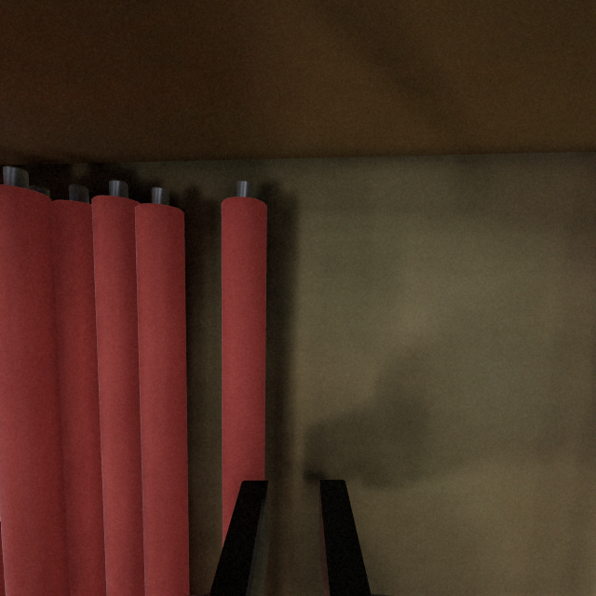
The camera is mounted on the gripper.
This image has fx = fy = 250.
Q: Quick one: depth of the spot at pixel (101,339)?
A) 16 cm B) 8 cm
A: B)
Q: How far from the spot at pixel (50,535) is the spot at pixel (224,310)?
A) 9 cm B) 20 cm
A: A)
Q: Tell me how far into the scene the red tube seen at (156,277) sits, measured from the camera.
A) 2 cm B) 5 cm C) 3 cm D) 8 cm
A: D)
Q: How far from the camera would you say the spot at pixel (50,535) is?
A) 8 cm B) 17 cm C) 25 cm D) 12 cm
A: A)
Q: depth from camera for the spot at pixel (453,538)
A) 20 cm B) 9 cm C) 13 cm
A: B)
